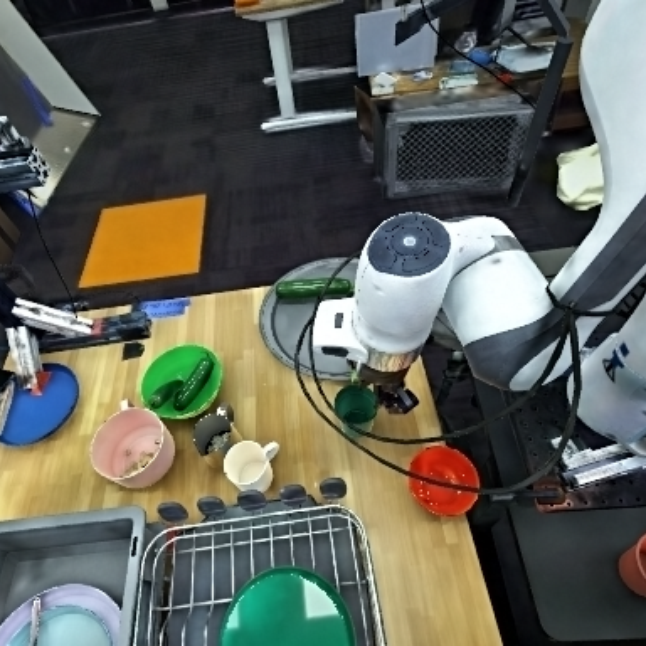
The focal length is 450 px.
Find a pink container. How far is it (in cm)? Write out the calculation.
Pixel: (145, 426)
Endpoints: (102, 423), (164, 474)
Size in pixels = √((164 - 102)² + (474 - 423)²) = 80 px
True size ≈ 14.2 cm
Depth = focal length · true size / size in pixels = 450 · 14.2 / 80 = 79.9 cm
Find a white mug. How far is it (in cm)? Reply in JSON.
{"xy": [256, 468], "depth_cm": 79.6}
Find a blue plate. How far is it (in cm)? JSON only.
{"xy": [42, 421], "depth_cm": 89.9}
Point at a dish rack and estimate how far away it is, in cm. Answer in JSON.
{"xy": [246, 552], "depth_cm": 70.1}
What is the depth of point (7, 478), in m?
0.84
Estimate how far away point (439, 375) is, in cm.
166.3
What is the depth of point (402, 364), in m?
0.50
